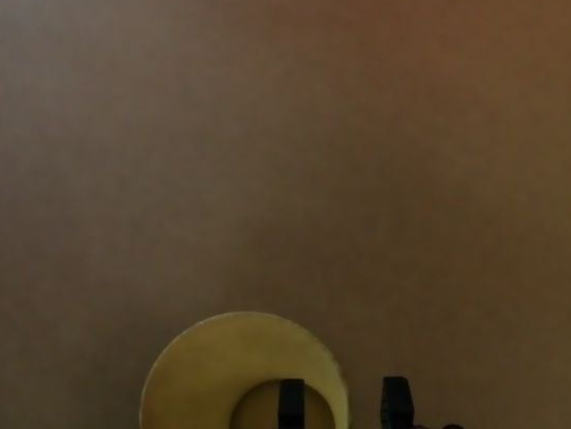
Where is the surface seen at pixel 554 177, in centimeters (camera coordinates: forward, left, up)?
(28.3, -15.1, 1.8)

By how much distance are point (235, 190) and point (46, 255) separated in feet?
0.409

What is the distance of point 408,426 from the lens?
0.156 m

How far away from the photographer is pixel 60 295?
303mm

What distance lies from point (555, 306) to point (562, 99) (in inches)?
5.24

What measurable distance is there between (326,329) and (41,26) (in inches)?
13.71

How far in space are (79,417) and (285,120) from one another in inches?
8.28

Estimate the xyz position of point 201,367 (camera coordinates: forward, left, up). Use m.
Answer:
(0.216, 0.034, -0.062)

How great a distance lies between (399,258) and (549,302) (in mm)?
82

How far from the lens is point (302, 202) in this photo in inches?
11.96

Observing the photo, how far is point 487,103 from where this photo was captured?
1.024ft

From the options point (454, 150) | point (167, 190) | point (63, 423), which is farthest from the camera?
point (167, 190)

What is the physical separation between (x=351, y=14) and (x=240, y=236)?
17.8 centimetres

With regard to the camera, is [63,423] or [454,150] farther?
[454,150]

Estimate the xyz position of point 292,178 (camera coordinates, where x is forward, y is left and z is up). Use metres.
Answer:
(0.312, -0.004, 0.020)

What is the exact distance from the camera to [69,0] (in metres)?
0.428

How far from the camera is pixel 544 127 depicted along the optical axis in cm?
29.8

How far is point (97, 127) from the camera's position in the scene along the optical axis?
13.96 inches

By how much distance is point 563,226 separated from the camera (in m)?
0.270

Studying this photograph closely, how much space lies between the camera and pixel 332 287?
0.279 metres

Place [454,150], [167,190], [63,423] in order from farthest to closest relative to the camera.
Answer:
1. [167,190]
2. [454,150]
3. [63,423]
